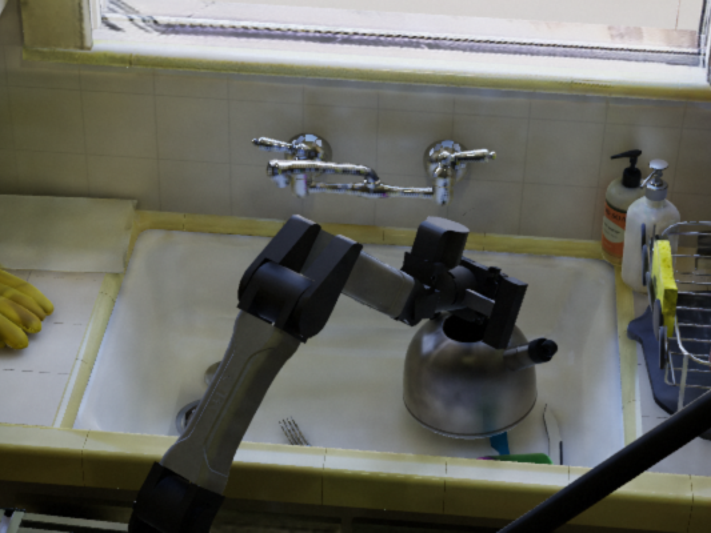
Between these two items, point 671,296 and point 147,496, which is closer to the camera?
point 147,496

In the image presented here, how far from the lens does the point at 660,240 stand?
229.4cm

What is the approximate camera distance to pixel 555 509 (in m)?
1.825

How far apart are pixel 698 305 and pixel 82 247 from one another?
89.6 cm

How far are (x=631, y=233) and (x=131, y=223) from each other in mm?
739

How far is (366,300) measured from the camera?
2.071 meters

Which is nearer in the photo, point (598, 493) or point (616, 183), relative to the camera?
point (598, 493)

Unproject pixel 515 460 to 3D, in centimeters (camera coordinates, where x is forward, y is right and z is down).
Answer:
(235.1, 21.6, 26.2)

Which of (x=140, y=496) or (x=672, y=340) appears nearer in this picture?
(x=140, y=496)

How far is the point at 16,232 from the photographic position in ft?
8.462

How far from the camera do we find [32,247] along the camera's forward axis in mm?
2556

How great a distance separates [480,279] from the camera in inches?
90.05

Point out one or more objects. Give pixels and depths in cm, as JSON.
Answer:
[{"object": "flat rectangular sheet", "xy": [74, 231], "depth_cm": 258.5}, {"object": "faucet swivel spout", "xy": [283, 176], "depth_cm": 238.5}, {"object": "yellow sponge", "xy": [660, 287], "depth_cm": 224.5}]

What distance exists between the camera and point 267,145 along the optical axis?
2453 millimetres

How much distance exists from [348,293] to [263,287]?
0.438 ft

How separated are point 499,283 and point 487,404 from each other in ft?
0.692

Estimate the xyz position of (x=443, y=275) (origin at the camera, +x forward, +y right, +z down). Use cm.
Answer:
(223.5, 11.3, 1.1)

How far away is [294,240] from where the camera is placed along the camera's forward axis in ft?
6.461
